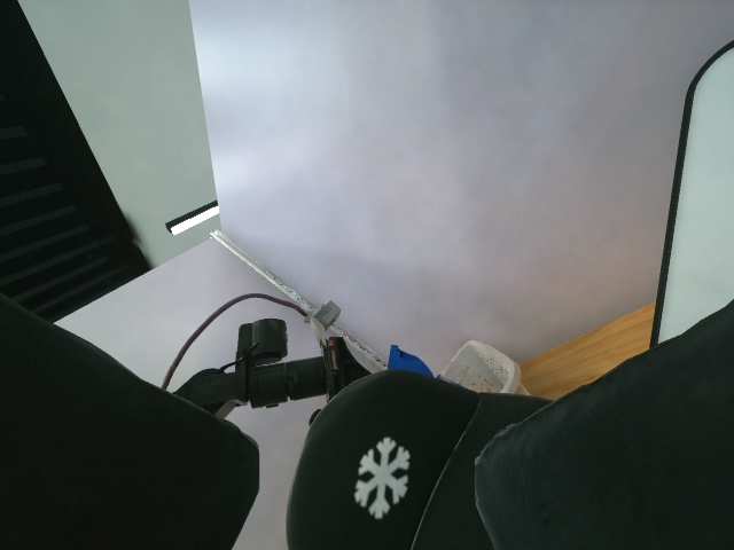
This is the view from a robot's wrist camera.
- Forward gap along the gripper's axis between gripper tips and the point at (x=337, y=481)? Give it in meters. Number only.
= 0.090
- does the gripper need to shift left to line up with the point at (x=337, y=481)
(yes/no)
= yes
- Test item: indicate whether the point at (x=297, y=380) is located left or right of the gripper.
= left
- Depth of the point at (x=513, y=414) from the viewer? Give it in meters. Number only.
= 0.154
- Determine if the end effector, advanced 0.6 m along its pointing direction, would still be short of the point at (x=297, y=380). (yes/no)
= no
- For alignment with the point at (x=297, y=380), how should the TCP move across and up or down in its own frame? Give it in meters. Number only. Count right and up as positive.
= -0.097, -0.109
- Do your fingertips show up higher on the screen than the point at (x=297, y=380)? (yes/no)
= no
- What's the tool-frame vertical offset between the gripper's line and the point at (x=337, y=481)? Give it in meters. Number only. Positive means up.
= -0.077
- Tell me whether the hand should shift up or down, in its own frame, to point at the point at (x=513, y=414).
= down
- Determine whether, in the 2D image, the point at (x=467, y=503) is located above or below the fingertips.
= below
